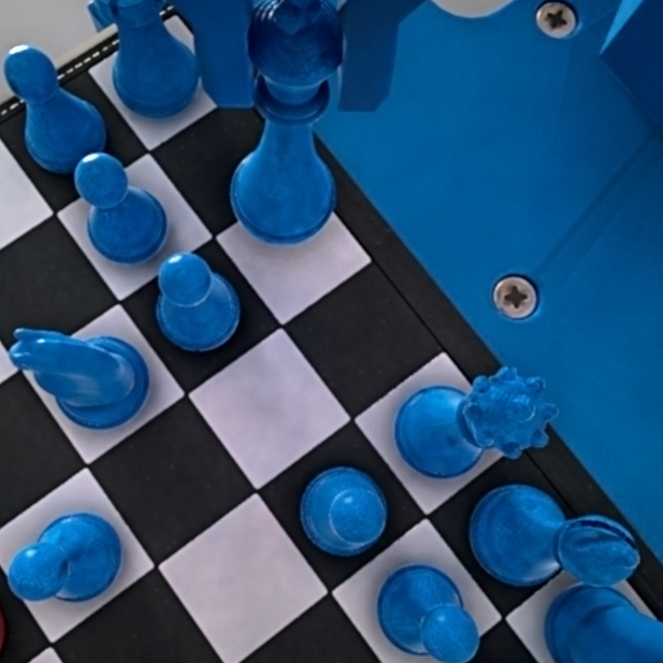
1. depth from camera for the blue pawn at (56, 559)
approx. 3 inches
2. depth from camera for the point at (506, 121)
approx. 5 inches
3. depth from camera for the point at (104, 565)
approx. 4 inches
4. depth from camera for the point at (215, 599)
approx. 4 inches
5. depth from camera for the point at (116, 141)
approx. 5 inches
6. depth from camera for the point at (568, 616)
approx. 4 inches
